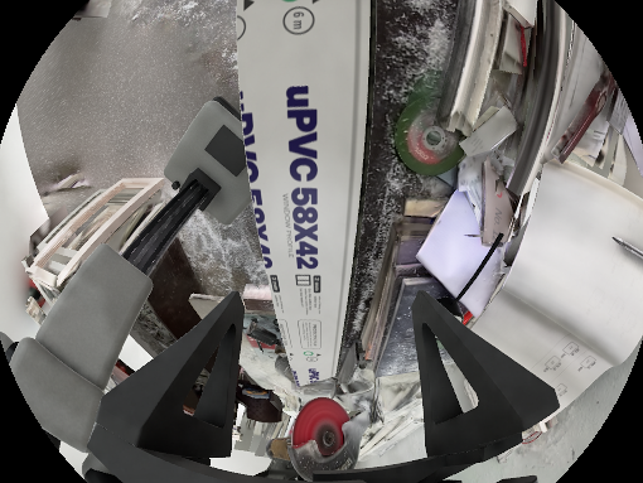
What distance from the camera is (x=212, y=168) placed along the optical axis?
935mm

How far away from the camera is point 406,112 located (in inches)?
7.45

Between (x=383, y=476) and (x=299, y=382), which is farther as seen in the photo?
(x=299, y=382)

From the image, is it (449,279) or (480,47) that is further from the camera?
(449,279)

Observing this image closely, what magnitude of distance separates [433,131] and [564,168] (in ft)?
0.49

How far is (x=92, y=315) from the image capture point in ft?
0.87

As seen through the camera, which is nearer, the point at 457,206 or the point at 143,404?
the point at 143,404

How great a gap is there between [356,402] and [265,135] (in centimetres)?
81.9

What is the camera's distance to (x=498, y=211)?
21.3cm

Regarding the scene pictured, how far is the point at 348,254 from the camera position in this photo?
0.14 metres

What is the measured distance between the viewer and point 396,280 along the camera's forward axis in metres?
0.25

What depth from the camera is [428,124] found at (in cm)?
19.4

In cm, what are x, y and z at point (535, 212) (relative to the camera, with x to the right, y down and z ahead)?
(21.6, -3.0, 16.2)

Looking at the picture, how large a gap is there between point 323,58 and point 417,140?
16.6 centimetres

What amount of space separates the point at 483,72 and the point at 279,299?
273 mm

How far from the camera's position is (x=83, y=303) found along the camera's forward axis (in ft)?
0.85

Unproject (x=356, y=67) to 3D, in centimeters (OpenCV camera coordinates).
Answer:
(1.4, -7.2, 7.6)
